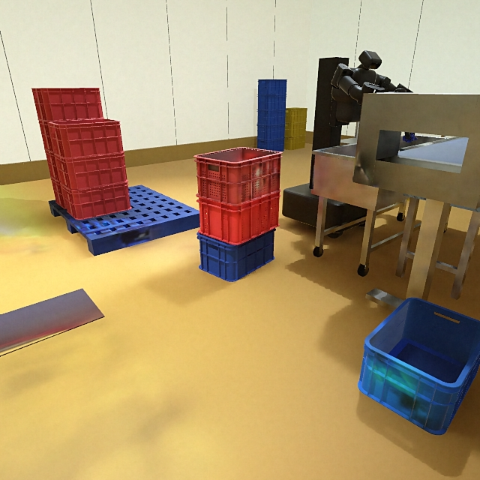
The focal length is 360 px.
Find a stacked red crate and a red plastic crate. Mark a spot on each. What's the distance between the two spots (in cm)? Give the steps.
Stacked red crate: pixel (255, 215), depth ≈ 225.0 cm
Red plastic crate: pixel (235, 180), depth ≈ 203.0 cm
Gap in the image plane ≈ 22.4 cm
Depth gap = 225.0 - 203.0 = 22.0 cm
Total distance = √(gap in the image plane² + depth gap²) = √(22.4² + 22.0²) = 31.4 cm
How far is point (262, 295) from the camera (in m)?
2.114
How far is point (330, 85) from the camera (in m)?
2.696
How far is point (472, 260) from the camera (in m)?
2.530
